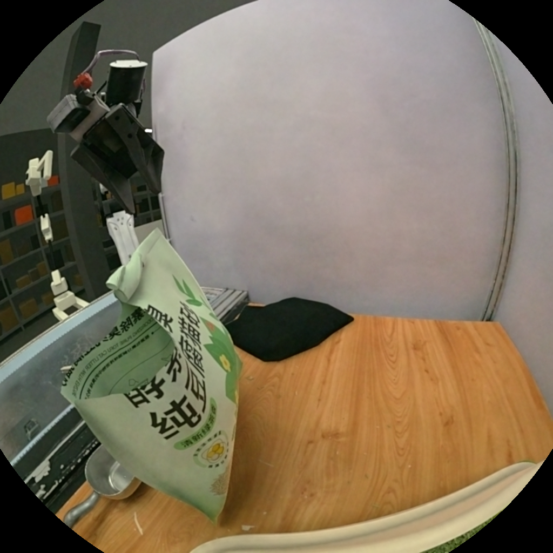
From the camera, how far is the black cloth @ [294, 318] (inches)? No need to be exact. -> Roughly 20 inches.
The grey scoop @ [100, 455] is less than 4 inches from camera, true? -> No.
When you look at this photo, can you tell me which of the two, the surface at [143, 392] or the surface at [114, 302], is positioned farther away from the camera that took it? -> The surface at [114, 302].
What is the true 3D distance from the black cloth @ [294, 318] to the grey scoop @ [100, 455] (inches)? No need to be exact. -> Roughly 18 inches.
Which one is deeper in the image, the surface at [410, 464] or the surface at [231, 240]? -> The surface at [231, 240].
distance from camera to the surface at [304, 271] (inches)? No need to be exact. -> Roughly 23 inches.
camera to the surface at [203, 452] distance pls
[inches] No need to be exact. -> Roughly 4 inches.
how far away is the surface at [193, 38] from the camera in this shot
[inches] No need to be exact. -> Roughly 15 inches.
